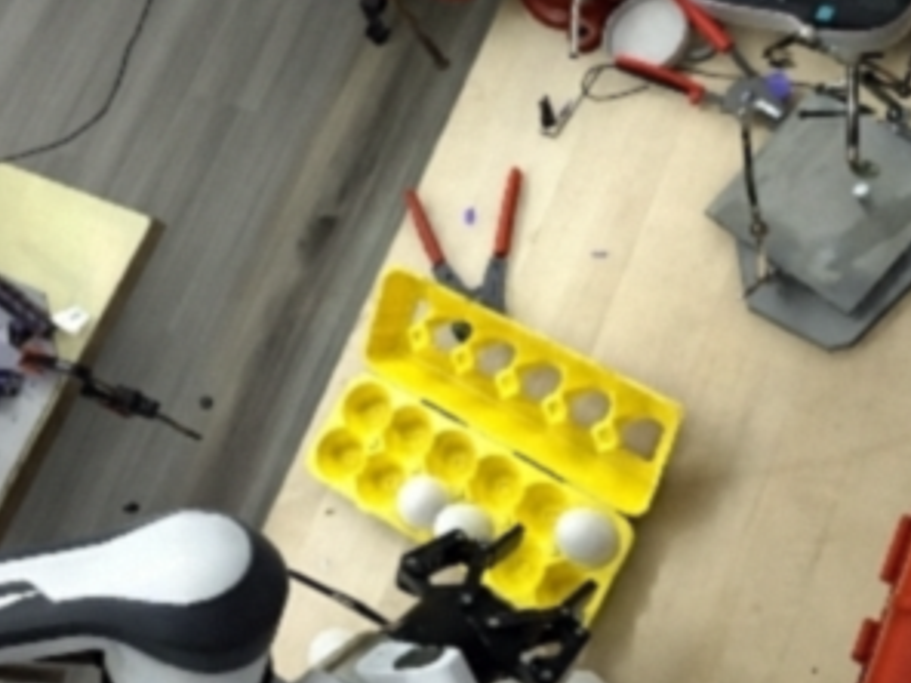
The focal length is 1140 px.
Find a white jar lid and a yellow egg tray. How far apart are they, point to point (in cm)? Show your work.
White jar lid: pixel (641, 35), depth: about 108.5 cm
Yellow egg tray: pixel (377, 423), depth: about 104.0 cm
Difference in the image plane: about 44.0 cm
Depth difference = 108.5 - 104.0 = 4.5 cm
Total distance = sqrt(difference in the image plane^2 + depth difference^2) = sqrt(44.0^2 + 4.5^2) = 44.2 cm
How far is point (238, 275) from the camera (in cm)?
229.7
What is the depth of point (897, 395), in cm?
89.9
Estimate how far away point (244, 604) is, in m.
0.63
